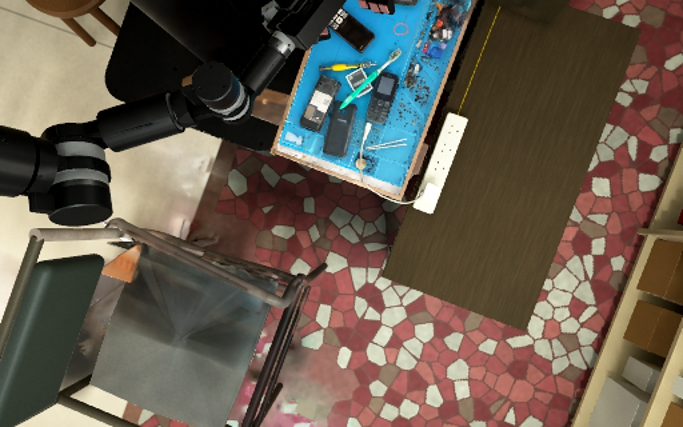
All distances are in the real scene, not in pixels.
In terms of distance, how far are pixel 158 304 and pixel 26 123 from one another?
1.173m

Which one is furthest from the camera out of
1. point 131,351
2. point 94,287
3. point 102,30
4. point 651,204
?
point 102,30

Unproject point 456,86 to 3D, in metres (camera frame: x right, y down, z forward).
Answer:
(0.300, -0.331, 1.282)

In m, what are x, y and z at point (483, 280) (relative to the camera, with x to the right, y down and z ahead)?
(0.368, 0.174, 1.275)

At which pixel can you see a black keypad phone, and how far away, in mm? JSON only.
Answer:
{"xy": [360, 38], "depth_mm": 1093}

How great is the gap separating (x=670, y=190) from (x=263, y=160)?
4.764 feet

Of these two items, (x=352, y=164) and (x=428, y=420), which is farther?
(x=428, y=420)

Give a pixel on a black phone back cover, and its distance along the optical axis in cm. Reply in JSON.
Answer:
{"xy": [340, 142], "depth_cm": 109.7}

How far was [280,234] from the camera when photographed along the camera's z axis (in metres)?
1.896

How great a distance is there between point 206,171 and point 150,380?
0.844 metres

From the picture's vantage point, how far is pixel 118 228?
1.279 meters

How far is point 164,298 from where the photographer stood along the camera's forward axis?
4.404ft

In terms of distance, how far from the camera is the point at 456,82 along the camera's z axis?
1282 millimetres

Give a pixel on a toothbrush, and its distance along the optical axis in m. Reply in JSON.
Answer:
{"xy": [350, 99], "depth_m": 1.092}

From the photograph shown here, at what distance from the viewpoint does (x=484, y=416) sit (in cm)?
182.7

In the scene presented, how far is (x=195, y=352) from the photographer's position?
4.496 feet

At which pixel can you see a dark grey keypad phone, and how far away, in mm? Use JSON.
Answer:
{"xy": [382, 102], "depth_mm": 1084}

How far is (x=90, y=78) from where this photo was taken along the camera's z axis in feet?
6.445

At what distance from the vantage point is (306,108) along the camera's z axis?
3.617ft

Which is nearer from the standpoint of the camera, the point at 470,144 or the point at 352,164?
the point at 352,164

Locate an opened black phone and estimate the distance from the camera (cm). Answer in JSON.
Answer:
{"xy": [318, 104], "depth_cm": 110.6}

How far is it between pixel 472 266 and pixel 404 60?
0.547 m
